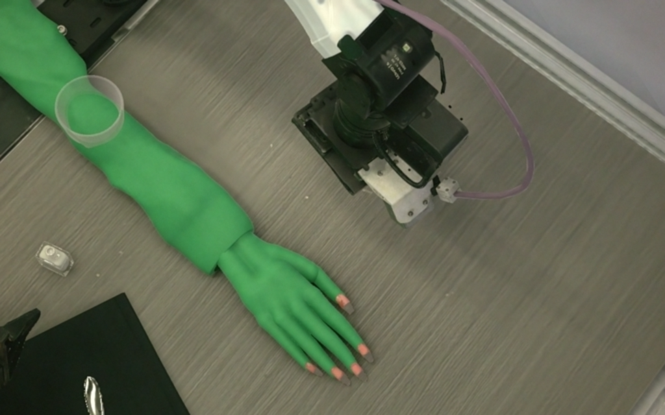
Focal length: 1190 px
The distance between the lens and the clear nail polish bottle at (49,259) is 124 centimetres.
The clear cup at (89,141) sits 126 centimetres from the camera.
The direct distance between the point at (396,133) and the clear nail polish bottle at (49,259) works out to 42 centimetres.
Seen from the camera, the silver fork at (91,384) lies at a depth of 123 centimetres.
